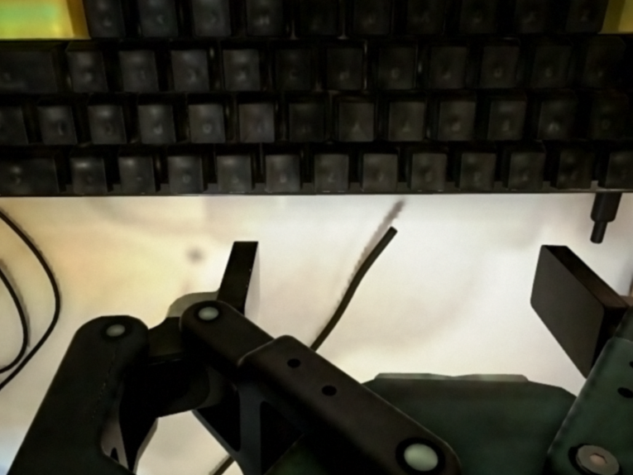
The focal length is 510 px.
Operator: Would the black wired earphones at (22, 366) be more than 0.7 m from the camera in this shot?
Robot: no
Operator: Is the spot at pixel (533, 255) nearer than 0.1 m to the camera or not?
Robot: no
Operator: Give me the range from the camera to the spot at pixel (336, 79).
Robot: ~0.190 m
Operator: What depth does the camera see the spot at pixel (250, 6) at?
Robot: ~0.180 m
Operator: What's the depth of the spot at pixel (51, 313) in this frame?
Robot: ~0.270 m
Operator: Any idea how far the spot at pixel (533, 255) is from the black wired earphones at (22, 366)?
Robot: ~0.279 m
Operator: Depth check: which is nearer the camera, the spot at pixel (327, 64) or the spot at pixel (122, 379)?
Robot: the spot at pixel (122, 379)
